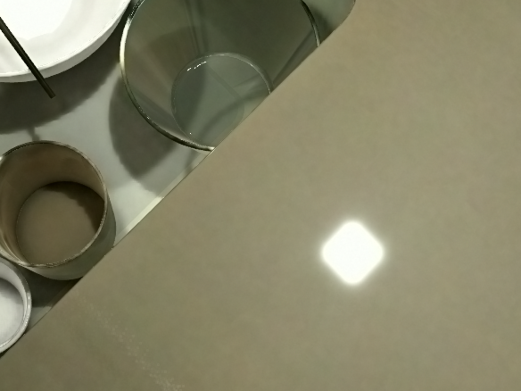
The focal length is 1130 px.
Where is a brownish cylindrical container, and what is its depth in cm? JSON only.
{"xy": [29, 208], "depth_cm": 72.6}
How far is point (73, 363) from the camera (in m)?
0.495
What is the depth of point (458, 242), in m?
0.518
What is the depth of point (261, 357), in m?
0.501
